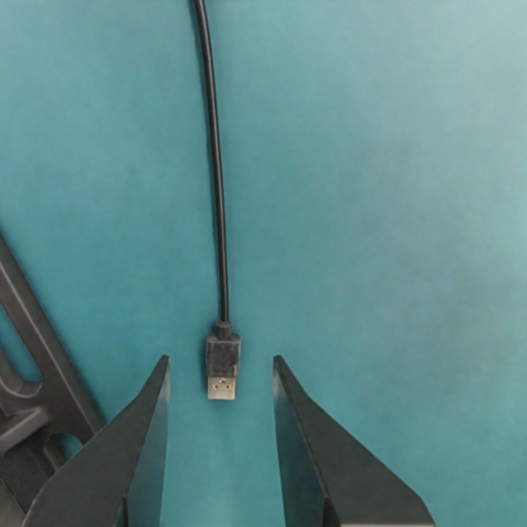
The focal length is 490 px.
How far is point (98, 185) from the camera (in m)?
0.178
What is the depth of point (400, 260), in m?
0.188
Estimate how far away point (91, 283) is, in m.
0.194
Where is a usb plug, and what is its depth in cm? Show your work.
Position in the image: (218, 383)
Opposite edges: (206, 358), (239, 359)
Apparent span = √((239 - 206)² + (359 - 358)²) = 33 px
Real span ≈ 1.4 cm
Distance from the camera = focal length · real span / apparent span = 490 · 1.4 / 33 = 20.8 cm
